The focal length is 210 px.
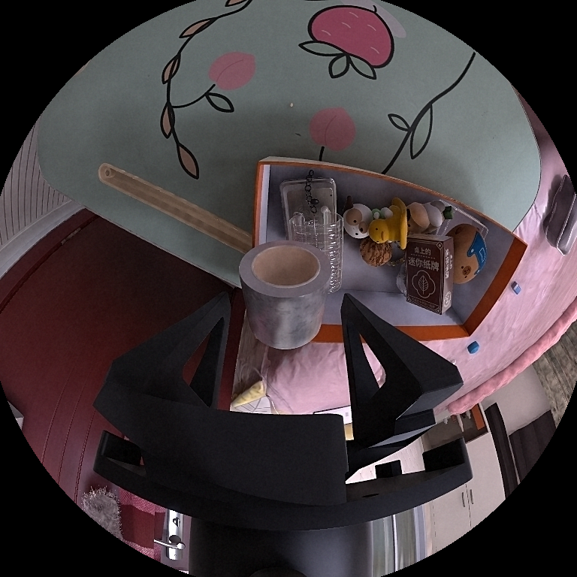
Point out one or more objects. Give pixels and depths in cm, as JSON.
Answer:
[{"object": "dog figurine", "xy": [366, 219], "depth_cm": 14.5}, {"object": "beige figure keychain", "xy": [424, 220], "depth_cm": 13.0}, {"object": "tape roll", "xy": [274, 279], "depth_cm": 12.7}, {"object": "brown plush capybara", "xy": [468, 243], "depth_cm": 12.0}, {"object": "maroon card box", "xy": [427, 252], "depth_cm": 13.6}]

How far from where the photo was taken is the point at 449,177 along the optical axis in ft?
0.448

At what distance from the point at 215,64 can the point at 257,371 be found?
0.634 metres

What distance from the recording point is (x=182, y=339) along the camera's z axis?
65mm

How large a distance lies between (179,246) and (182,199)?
0.050m

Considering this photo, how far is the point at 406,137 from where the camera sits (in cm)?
12.1

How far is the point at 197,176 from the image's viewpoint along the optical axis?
14.5 cm

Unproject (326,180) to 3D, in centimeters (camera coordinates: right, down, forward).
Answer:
(2.7, -7.8, 13.6)

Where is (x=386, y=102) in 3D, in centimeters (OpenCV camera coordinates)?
(7.6, -14.5, 10.3)

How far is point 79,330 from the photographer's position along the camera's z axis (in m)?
0.345

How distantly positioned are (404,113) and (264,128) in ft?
0.376

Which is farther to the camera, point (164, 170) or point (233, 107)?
point (164, 170)

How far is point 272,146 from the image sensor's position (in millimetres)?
133

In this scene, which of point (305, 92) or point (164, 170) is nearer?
point (305, 92)

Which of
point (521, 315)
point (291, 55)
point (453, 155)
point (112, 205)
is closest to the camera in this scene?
point (291, 55)

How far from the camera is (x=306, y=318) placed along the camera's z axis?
0.098m

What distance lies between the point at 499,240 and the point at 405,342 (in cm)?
20.9

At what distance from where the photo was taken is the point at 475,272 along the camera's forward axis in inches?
5.21
